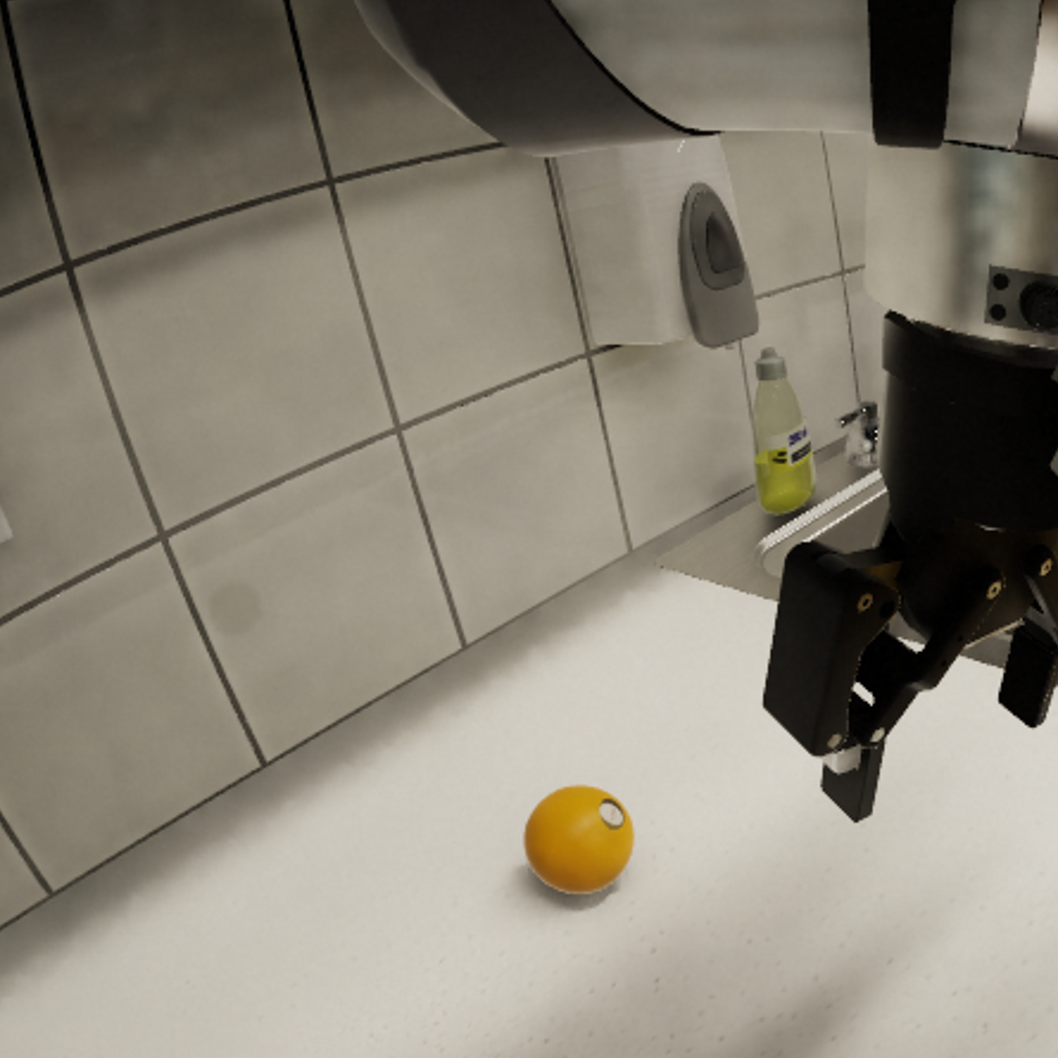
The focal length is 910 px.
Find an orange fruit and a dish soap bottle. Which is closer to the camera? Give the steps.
Orange fruit: at (576, 842), depth ≈ 46.8 cm
Dish soap bottle: at (773, 441), depth ≈ 84.2 cm
Compare the depths: 46.8 < 84.2
Closer to the camera: orange fruit
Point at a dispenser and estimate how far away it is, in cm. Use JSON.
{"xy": [702, 286], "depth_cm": 70.2}
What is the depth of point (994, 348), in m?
0.204
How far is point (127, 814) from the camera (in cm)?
60.3
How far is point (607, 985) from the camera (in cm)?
43.7
